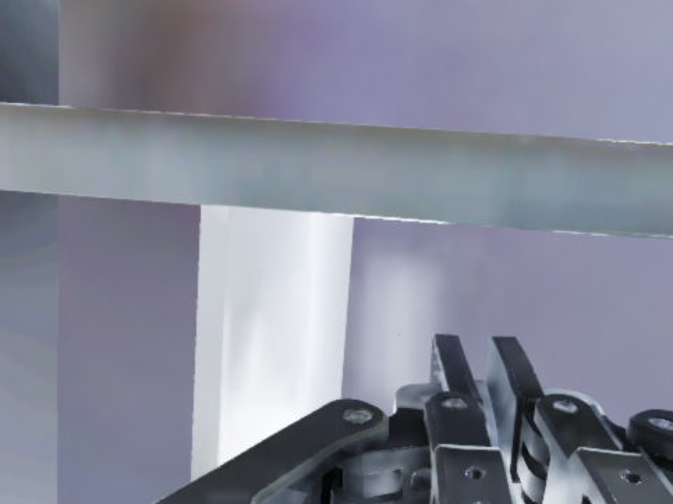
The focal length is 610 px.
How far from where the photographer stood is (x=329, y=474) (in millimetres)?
122

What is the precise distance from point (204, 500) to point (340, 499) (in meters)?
0.035

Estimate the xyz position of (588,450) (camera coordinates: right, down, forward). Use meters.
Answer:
(0.041, 0.033, 0.097)

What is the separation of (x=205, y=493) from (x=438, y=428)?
4.4cm

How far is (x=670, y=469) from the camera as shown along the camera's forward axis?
109mm

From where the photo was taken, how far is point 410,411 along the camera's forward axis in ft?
0.420

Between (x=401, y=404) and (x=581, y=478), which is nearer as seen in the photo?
(x=581, y=478)

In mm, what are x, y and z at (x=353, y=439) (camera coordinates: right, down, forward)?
(3, 34, 109)

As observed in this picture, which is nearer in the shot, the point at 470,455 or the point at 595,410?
the point at 470,455

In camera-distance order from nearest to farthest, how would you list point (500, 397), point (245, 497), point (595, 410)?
point (245, 497), point (595, 410), point (500, 397)

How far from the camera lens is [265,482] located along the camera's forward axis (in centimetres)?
9.5

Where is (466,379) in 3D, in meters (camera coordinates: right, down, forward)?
(0.030, 0.030, 0.138)

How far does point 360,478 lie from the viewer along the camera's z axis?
0.378 ft

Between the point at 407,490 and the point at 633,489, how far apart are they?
0.043 meters

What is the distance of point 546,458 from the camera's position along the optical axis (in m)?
0.119

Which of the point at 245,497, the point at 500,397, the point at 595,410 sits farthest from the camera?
the point at 500,397

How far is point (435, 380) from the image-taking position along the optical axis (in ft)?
0.504

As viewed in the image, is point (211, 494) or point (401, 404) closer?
point (211, 494)

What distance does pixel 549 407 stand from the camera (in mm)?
118

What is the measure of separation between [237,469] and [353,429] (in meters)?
0.023

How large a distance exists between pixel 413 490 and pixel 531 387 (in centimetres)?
3.6

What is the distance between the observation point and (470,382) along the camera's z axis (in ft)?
0.448

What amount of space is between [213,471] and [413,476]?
0.143ft
